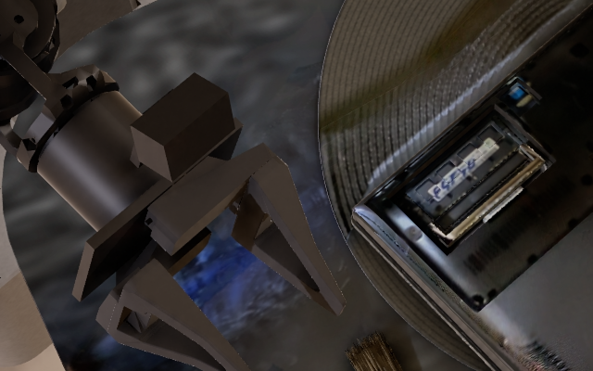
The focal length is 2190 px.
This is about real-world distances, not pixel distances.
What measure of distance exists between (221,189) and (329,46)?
0.298 m

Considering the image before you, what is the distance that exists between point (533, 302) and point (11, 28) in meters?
0.349

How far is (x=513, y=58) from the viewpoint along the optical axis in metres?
1.327

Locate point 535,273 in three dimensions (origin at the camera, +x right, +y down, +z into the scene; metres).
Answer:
(0.135, 0.050, 1.240)

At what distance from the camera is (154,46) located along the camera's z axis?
135.3cm

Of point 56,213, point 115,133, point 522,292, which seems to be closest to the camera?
point 115,133

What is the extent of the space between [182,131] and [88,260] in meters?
0.097

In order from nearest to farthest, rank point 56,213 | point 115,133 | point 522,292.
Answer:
point 115,133 → point 522,292 → point 56,213

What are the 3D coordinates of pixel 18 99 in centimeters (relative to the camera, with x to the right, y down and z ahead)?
(-14.1, -4.4, 111.2)

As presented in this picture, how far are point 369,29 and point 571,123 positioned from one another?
146 mm

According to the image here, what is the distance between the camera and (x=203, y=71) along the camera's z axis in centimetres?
134.4

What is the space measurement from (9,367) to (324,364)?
2.890ft

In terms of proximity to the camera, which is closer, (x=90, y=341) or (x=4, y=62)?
(x=4, y=62)

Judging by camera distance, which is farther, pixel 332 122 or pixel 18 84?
pixel 332 122

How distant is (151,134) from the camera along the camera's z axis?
98.8 cm

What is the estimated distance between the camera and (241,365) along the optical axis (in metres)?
1.043

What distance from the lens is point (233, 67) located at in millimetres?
1344

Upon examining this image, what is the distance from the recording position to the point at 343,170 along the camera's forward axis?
1.310 metres

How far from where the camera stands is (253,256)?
1.297 meters

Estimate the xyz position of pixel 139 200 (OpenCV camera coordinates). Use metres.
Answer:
(-0.075, 0.007, 1.048)

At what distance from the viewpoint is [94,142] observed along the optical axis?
3.487 feet

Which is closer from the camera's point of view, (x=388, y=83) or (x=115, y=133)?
(x=115, y=133)

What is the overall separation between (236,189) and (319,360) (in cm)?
23.3
